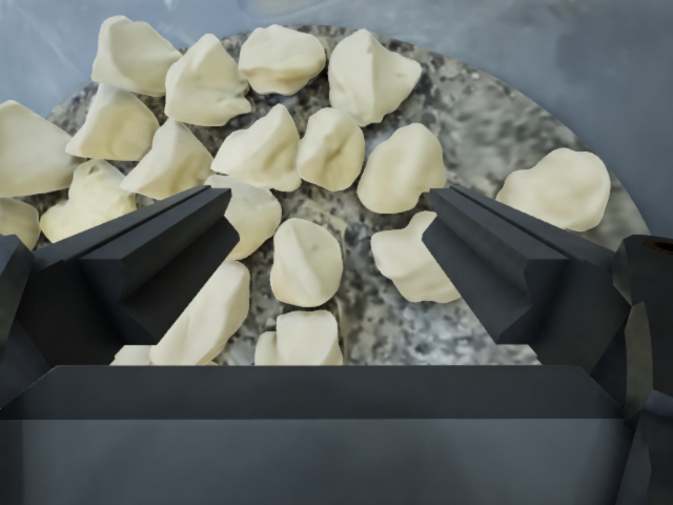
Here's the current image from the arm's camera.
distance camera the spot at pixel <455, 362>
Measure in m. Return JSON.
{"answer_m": 0.163}
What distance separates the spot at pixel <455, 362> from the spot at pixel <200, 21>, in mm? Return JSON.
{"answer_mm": 336}
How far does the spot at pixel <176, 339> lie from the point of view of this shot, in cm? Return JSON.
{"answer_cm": 14.6}
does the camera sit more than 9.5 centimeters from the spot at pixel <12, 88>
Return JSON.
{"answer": true}
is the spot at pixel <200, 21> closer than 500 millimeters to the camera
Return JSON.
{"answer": true}
